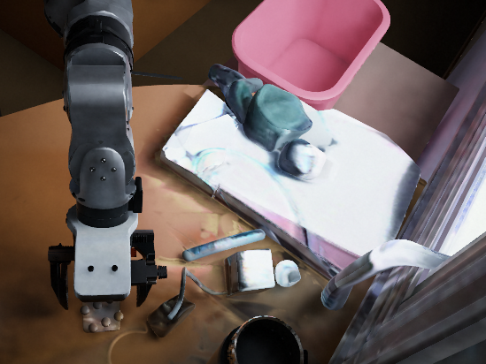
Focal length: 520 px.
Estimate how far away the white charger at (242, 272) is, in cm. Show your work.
Real size ≈ 5.6 cm
Opposite edges: (224, 275), (272, 269)
Apparent size = √((272 − 224)² + (275 − 269)²) = 48 px
Depth = focal length × real size ÷ apparent size = 520 × 5.6 ÷ 48 = 60.7 cm
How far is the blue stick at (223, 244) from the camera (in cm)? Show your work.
Real size ≈ 10.7 cm
Opposite edges: (182, 257), (264, 232)
Apparent size = √((264 − 182)² + (257 − 232)²) = 86 px
Depth = focal length × real size ÷ apparent size = 520 × 10.7 ÷ 86 = 64.7 cm
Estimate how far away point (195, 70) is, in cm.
181.3
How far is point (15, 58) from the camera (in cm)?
170.2
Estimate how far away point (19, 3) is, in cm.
158.4
